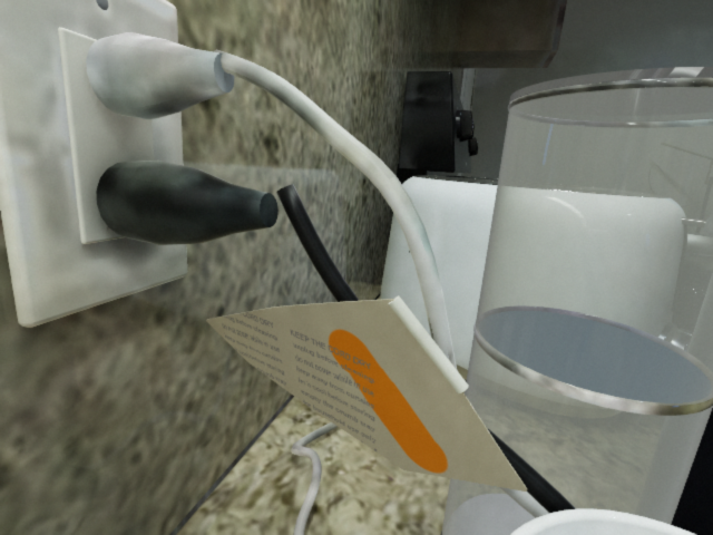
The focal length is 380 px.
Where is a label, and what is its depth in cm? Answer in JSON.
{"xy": [306, 348], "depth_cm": 15.4}
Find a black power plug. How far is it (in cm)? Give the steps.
Position in the image: (206, 205)
Edge pixels: (97, 190), (272, 225)
Span in the image = sqrt((272 - 97)^2 + (225 - 190)^2) = 178 px
Real span: about 6.2 cm
Depth = focal length * real span / span in the image = 380 * 6.2 / 178 = 13.2 cm
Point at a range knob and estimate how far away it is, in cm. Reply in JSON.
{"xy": [465, 125], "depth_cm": 63.0}
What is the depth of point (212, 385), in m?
0.226
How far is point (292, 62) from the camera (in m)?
0.262
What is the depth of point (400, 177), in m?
0.611
